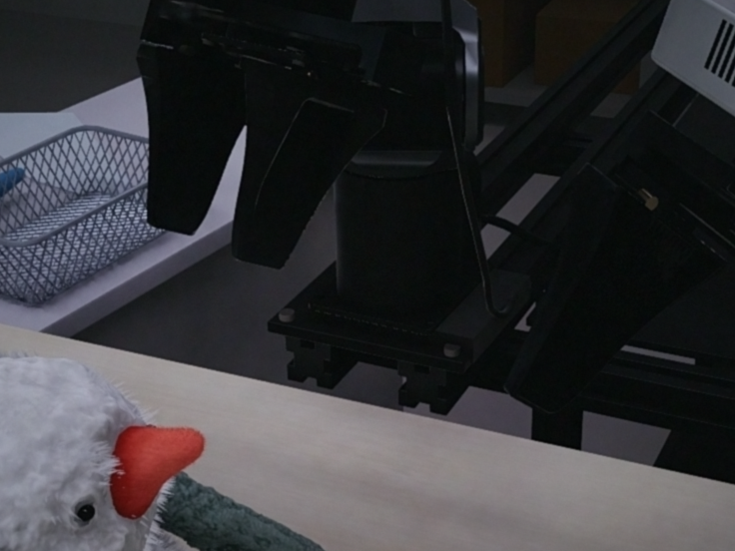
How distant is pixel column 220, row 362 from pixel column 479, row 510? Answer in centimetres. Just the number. 51
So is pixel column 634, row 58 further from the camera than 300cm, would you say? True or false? false
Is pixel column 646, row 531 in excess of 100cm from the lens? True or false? false
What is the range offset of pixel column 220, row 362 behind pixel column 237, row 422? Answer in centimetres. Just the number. 40
